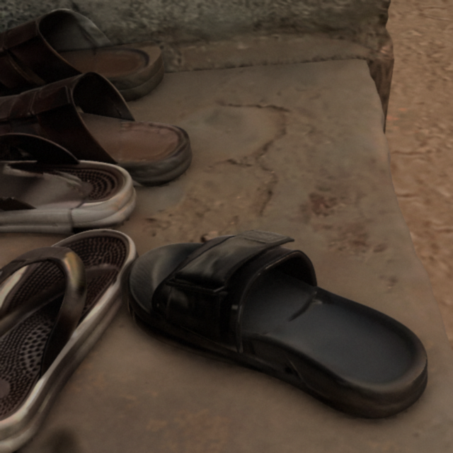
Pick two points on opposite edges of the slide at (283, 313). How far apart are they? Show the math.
Actual span ≈ 11.0 cm
Edges: (260, 372), (306, 255)
Apparent span = √((306 - 260)² + (372 - 255)²) = 126 px
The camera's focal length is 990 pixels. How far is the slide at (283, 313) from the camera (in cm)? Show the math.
Distance = focal length × actual span / apparent span = 990 × 11.0 / 126 = 86.4 cm
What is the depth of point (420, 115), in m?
1.657
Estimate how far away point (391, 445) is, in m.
0.765
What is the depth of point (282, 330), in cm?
82.7
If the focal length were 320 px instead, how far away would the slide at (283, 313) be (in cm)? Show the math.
Distance = focal length × actual span / apparent span = 320 × 11.0 / 126 = 27.9 cm
